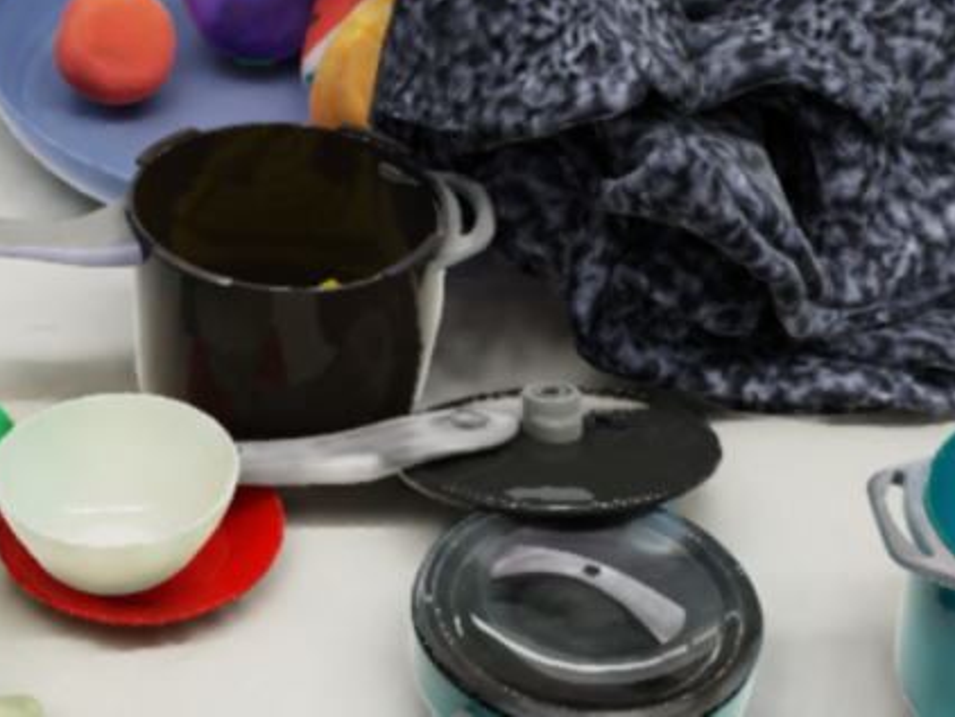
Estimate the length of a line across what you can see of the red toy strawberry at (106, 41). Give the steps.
Actual size ≈ 5.0 cm
Edge pixels: (54, 41), (173, 41)
Size in pixels = 173 - 54 = 119 px
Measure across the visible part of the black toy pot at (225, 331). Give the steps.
Actual size ≈ 10.6 cm
Edge pixels: (138, 370), (266, 122)
Size in pixels = √((266 - 138)² + (370 - 122)²) = 279 px
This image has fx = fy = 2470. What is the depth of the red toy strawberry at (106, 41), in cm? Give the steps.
Depth = focal length · actual size / size in pixels = 2470 · 5.0 / 119 = 103.8 cm
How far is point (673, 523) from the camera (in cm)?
83.1
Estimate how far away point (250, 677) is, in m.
0.808
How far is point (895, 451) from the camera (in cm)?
92.9
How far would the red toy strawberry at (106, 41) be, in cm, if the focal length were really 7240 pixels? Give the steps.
Depth = focal length · actual size / size in pixels = 7240 · 5.0 / 119 = 304.2 cm
